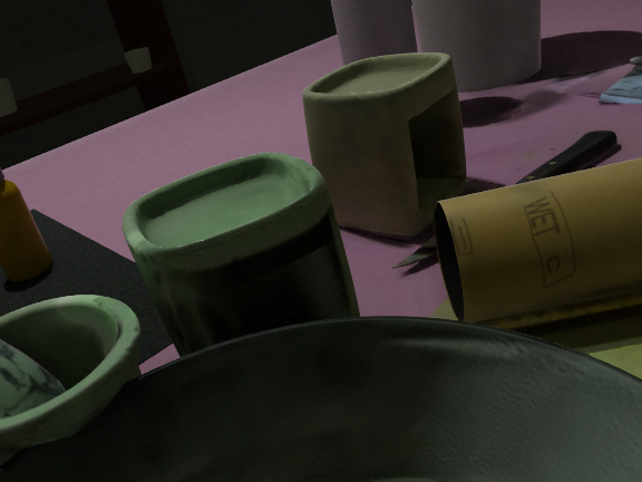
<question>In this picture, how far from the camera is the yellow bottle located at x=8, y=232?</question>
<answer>approx. 17.8 inches</answer>
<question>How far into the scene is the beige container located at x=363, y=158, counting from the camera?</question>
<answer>approx. 15.3 inches</answer>
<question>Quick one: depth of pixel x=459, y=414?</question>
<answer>approx. 8.7 inches</answer>
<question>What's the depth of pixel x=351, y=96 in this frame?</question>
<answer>approx. 14.6 inches</answer>
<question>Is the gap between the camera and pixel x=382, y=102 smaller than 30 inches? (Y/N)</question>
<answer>Y</answer>
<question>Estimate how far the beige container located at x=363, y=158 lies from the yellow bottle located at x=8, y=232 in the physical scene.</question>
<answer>approx. 10.4 inches</answer>
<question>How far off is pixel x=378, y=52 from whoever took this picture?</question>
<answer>approx. 21.2 inches</answer>
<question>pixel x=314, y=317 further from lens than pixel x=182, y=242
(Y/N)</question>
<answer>Y</answer>
